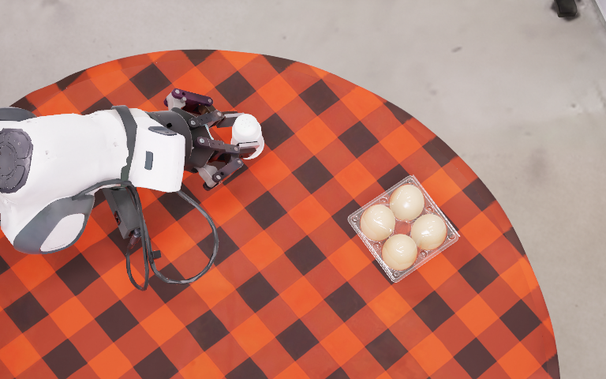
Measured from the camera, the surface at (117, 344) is 4.7 ft away.
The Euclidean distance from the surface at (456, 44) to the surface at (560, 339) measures 2.2 ft.
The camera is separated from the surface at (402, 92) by 7.7 ft.
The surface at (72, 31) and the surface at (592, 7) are 3.7 ft apart.
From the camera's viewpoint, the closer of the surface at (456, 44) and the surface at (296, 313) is the surface at (296, 313).
